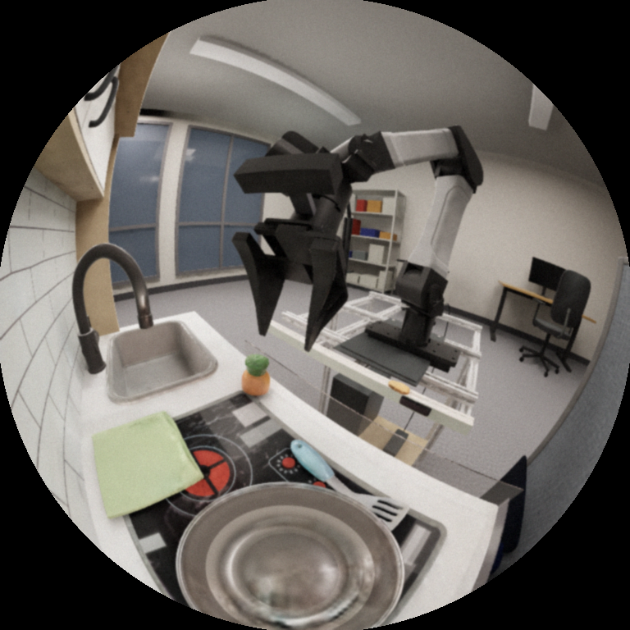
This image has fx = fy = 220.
Say how far the green folded cloth @ (145, 468) is from the slotted spatula @ (312, 458).
1) 32.1 cm 2) 15.6 cm
2
Find the depth of point (304, 560).
1) 8.1 cm 2) 4.4 cm
1
How far off is the slotted spatula @ (312, 458) from whoever took this picture?
1) 16.7 cm 2) 8.0 cm
1
Which sits in front relative to the camera, point (294, 559) or the green folded cloth @ (145, 468)?
1) point (294, 559) 2) the green folded cloth @ (145, 468)
1
Can you measure point (226, 467) to point (304, 560)?
1) 88.4 cm 2) 43.6 cm 3) 10.6 cm 4) 21.4 cm
3
Give me the depth of point (321, 550).
1) 19.2 cm 2) 9.0 cm 3) 4.2 cm
2
Point (276, 267) and point (294, 559): distance?
1) 28.4 cm 2) 15.4 cm
1
